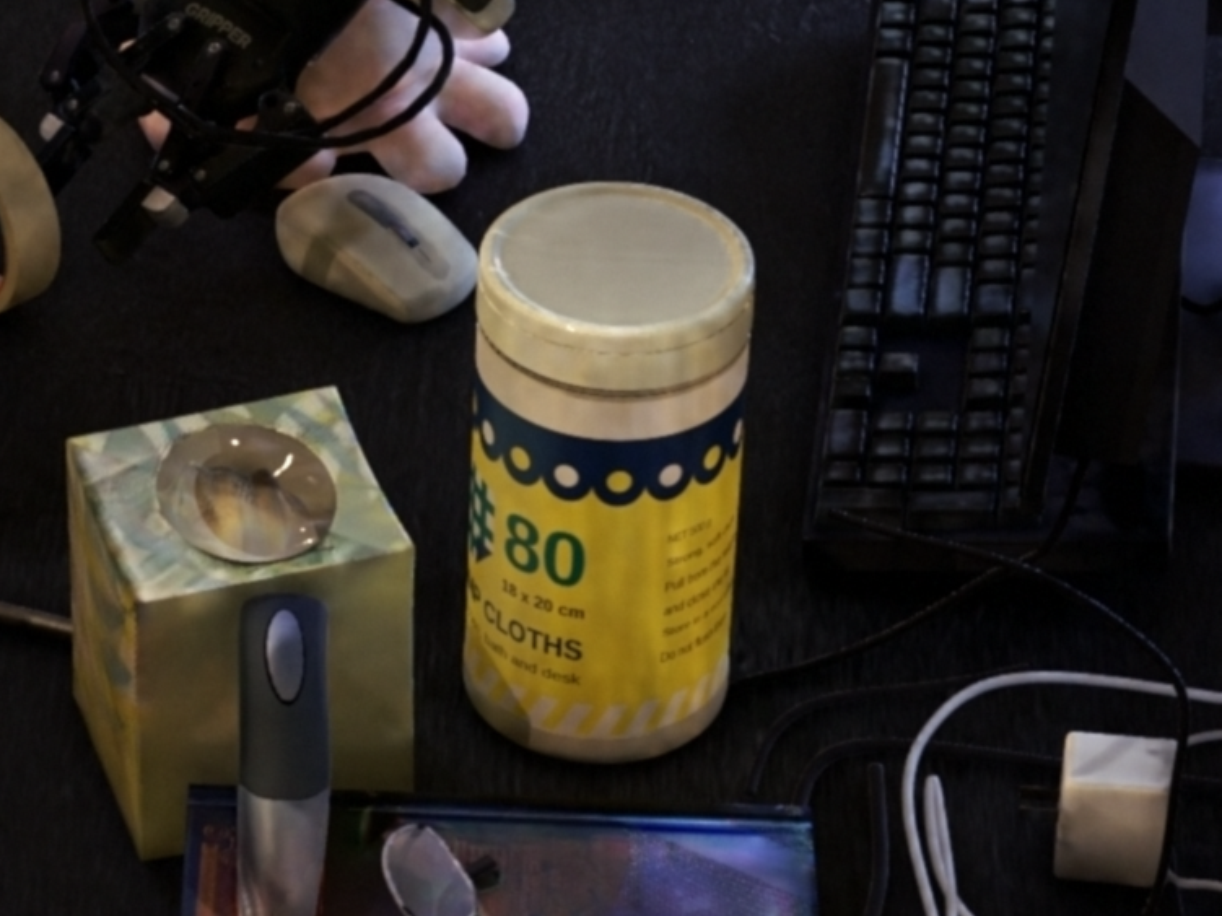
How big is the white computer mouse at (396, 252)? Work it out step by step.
Actual size ≈ 9.3 cm
Edge pixels: (287, 198), (471, 290)
Size in pixels = √((471 - 287)² + (290 - 198)²) = 206 px
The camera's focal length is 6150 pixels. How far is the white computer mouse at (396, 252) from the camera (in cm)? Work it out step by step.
Distance = focal length · actual size / size in pixels = 6150 · 9.3 / 206 = 277.6 cm
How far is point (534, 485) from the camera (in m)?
2.399
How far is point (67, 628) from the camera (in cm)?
252.1
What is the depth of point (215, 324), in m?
2.711
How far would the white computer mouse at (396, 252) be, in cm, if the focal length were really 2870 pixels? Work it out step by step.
Distance = focal length · actual size / size in pixels = 2870 · 9.3 / 206 = 129.6 cm
